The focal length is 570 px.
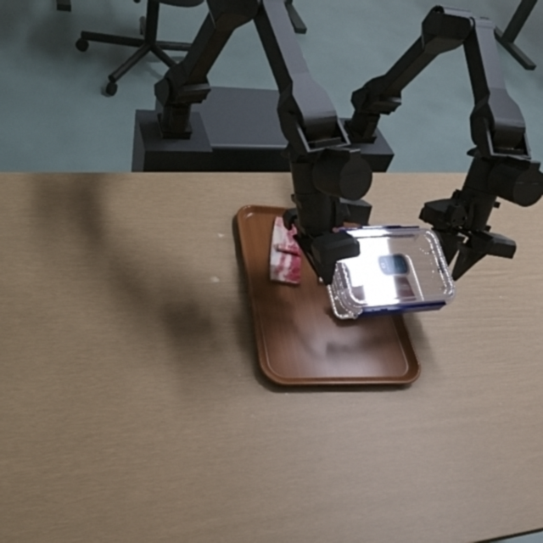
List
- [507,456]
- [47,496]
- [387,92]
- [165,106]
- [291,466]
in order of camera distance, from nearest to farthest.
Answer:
[47,496], [291,466], [507,456], [165,106], [387,92]

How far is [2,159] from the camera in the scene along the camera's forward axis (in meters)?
2.071

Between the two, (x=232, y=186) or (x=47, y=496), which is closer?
(x=47, y=496)

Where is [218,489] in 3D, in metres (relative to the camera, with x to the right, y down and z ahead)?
(-0.068, 0.279, 0.727)

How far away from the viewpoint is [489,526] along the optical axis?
2.565ft

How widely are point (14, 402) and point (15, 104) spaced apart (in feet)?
6.238

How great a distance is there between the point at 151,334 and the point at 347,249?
1.048ft

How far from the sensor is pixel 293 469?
769 millimetres

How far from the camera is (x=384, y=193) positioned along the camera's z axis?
123.0 centimetres

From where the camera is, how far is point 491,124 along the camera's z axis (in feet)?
2.846

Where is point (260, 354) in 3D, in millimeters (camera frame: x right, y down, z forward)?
(-16, 125, 863)

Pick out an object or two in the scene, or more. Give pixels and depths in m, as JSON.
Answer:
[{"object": "clear plastic food container", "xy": [333, 290], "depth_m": 0.921}, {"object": "clear lid", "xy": [411, 260], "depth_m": 0.944}, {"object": "brown wooden tray", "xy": [355, 348], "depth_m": 0.926}]

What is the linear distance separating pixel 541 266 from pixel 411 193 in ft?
1.019

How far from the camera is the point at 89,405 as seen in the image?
0.761 meters

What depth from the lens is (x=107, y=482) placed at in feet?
2.301

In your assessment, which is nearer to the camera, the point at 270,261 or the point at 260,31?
the point at 260,31

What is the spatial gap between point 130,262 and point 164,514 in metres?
0.409

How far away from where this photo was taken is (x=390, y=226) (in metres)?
0.961
